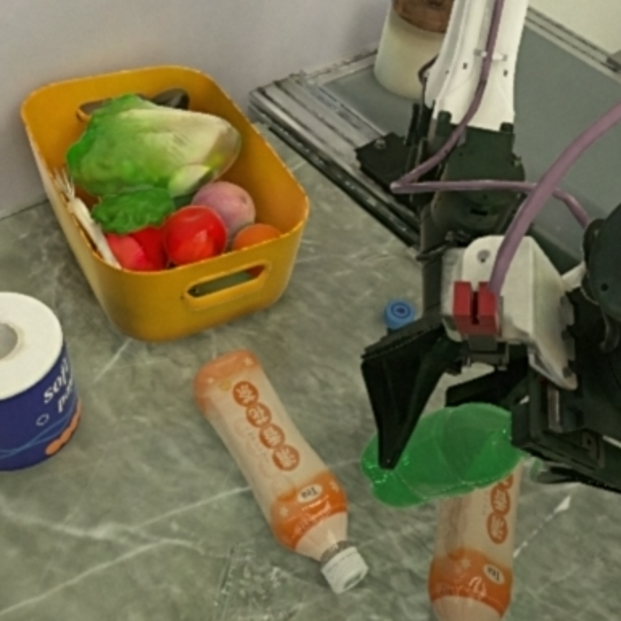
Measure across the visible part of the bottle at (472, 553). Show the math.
Physical size ≈ 6.3 cm
Edge pixels: (433, 550), (513, 557)
Apparent size = sqrt((513 - 433)^2 + (557 - 550)^2) = 80 px
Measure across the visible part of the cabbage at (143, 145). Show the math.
Physical size ≈ 16.9 cm
Edge pixels: (74, 144), (241, 147)
Apparent size = sqrt((241 - 74)^2 + (147 - 144)^2) = 167 px
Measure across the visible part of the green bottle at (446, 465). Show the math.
Physical size ≈ 6.0 cm
Edge pixels: (427, 413), (457, 496)
Apparent size = sqrt((457 - 427)^2 + (496 - 413)^2) = 88 px
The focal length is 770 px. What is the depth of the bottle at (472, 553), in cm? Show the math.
Distance from the camera = focal length * physical size / apparent size = 770 * 6.3 / 80 = 60.6 cm
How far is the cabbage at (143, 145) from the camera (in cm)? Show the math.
Distance from the camera = focal length * physical size / apparent size = 770 * 16.9 / 167 = 77.9 cm
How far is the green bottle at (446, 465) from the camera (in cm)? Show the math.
Distance from the camera = focal length * physical size / apparent size = 770 * 6.0 / 88 = 52.5 cm
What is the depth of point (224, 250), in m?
0.770
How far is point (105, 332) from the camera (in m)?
0.746
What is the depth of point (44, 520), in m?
0.610
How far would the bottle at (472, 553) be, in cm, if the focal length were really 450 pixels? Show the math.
Distance from the camera = focal length * physical size / apparent size = 450 * 6.3 / 80 = 35.4 cm
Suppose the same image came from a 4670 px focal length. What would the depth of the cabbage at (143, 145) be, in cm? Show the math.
Distance from the camera = focal length * physical size / apparent size = 4670 * 16.9 / 167 = 472.6 cm
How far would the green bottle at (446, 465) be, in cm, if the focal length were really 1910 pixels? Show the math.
Distance from the camera = focal length * physical size / apparent size = 1910 * 6.0 / 88 = 130.2 cm
